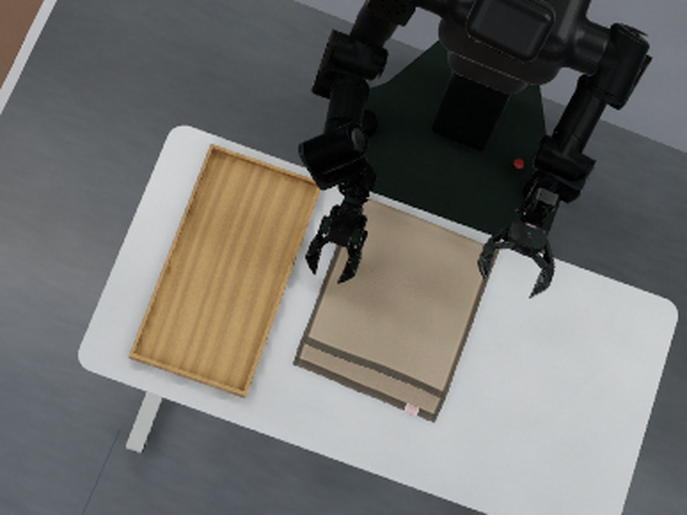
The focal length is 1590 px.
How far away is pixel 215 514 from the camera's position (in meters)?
4.062

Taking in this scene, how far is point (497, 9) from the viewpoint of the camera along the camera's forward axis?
9.661 ft

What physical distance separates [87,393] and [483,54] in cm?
154.1

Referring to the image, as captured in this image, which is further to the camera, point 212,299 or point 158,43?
point 158,43

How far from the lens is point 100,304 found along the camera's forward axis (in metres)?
3.384

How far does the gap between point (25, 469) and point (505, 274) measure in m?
1.383

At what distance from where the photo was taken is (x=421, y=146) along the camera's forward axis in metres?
4.087

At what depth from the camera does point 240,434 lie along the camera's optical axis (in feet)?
13.549

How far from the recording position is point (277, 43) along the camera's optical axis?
14.666 feet

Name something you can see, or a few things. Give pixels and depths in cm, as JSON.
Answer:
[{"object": "wooden tray", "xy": [199, 329], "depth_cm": 338.1}]

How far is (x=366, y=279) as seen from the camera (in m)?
3.456

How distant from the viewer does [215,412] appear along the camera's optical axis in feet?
10.946

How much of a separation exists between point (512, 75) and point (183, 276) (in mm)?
820

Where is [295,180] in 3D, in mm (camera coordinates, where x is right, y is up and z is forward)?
(-105, 170, 3508)

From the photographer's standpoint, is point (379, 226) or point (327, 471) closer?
point (379, 226)

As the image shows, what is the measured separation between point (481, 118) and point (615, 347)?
74.9 centimetres

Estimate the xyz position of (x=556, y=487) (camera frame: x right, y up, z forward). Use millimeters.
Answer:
(453, -488, 3359)
